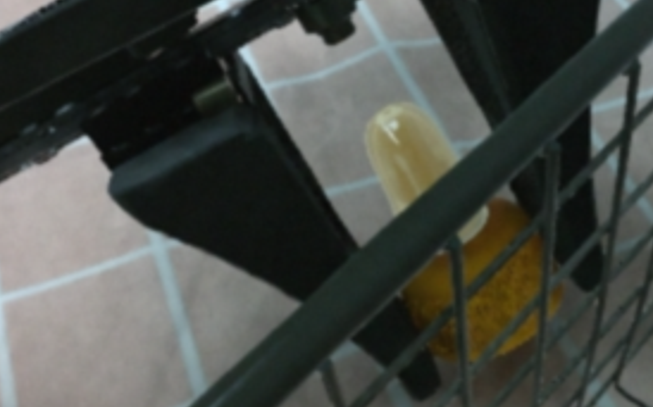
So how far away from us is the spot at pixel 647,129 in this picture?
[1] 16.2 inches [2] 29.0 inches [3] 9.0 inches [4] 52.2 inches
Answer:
[3]
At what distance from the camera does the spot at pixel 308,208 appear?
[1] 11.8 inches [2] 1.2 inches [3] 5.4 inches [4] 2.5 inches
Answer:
[3]
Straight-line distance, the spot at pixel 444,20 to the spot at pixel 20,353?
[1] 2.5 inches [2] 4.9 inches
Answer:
[2]
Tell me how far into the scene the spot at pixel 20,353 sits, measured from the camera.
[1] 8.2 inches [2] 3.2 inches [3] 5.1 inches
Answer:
[1]
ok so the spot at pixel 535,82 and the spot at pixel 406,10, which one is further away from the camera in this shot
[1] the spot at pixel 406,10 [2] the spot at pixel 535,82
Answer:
[1]
